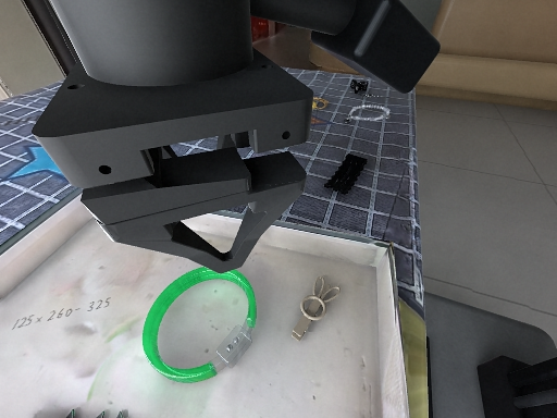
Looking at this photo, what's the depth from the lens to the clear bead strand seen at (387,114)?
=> The clear bead strand seen at (387,114) lies at roughly 43.2 cm from the camera.
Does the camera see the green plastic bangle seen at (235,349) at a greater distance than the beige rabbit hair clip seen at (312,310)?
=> nope
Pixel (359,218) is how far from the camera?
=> From the viewpoint of this photo, pixel (359,218) is 26.3 cm away.
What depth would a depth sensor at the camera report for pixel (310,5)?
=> The camera sees pixel (310,5) at a depth of 8.7 cm.
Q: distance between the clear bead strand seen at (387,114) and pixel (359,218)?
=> A string stretched from the clear bead strand seen at (387,114) to pixel (359,218) would measure 26.8 cm.
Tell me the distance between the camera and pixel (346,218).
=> The distance between the lens and pixel (346,218) is 26.2 cm.
